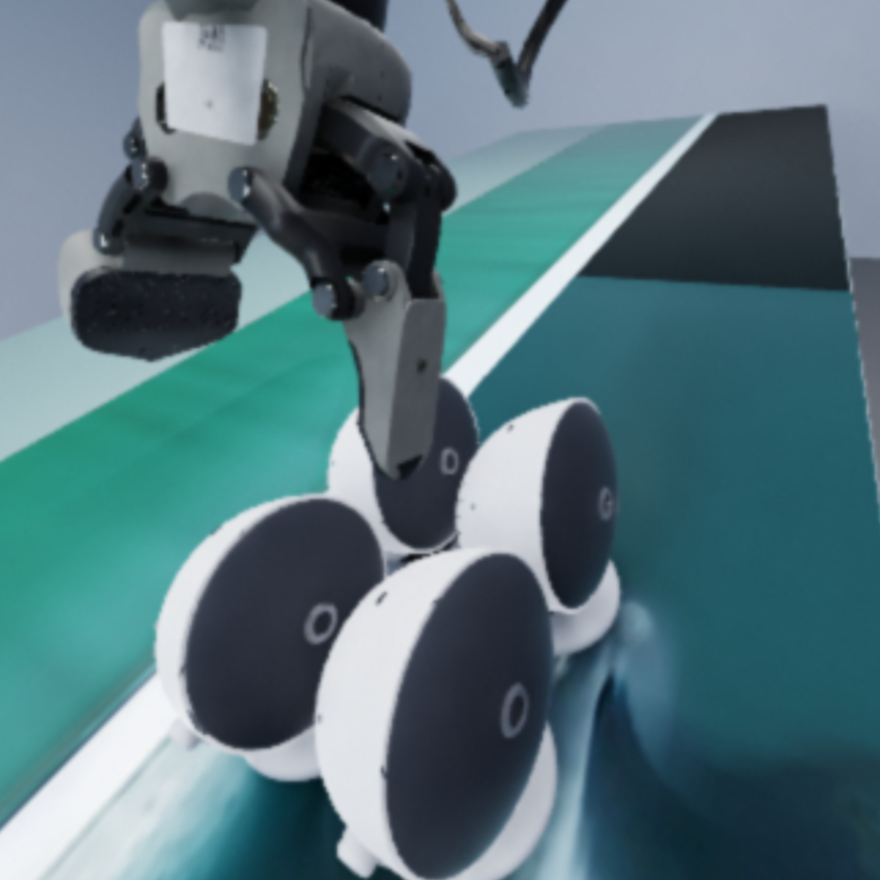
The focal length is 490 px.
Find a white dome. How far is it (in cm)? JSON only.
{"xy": [461, 741], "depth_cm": 16.1}
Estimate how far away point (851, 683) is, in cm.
25.9
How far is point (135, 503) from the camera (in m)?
0.462
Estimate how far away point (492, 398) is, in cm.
52.6
